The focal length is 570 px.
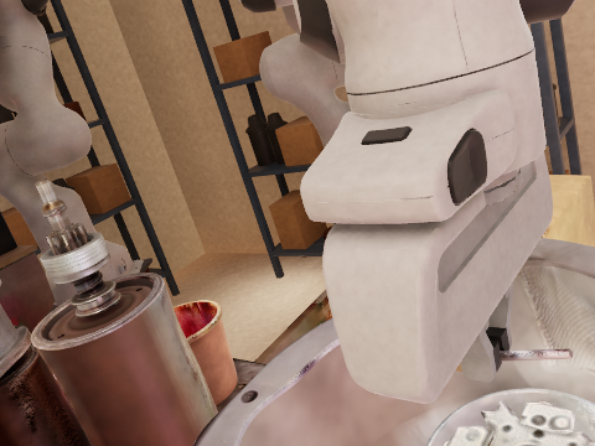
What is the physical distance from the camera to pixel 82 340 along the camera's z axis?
19.90 inches

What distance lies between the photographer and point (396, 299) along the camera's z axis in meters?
0.215

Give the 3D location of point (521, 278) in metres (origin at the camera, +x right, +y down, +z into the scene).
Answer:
(0.167, 0.041, 0.419)

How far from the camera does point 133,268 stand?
4.208 feet

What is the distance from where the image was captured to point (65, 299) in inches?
45.19

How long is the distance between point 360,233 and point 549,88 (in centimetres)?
189.8

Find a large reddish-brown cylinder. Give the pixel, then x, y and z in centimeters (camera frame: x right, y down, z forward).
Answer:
(153, 393), at (-13.5, 16.0, 53.6)

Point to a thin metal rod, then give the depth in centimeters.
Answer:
(568, 354), 28.5 centimeters

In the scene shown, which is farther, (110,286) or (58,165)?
(58,165)

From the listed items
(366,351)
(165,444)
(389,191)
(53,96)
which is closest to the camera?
(389,191)

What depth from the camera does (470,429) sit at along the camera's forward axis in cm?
35.0

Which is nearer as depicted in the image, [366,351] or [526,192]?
[366,351]

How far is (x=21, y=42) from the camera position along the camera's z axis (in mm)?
1123

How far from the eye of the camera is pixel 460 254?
25.3cm

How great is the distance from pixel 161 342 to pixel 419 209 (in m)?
0.398

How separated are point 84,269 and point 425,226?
15.69 inches

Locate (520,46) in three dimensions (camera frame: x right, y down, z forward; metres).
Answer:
(0.093, -0.074, 0.233)

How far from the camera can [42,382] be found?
634mm

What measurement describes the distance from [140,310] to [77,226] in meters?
0.102
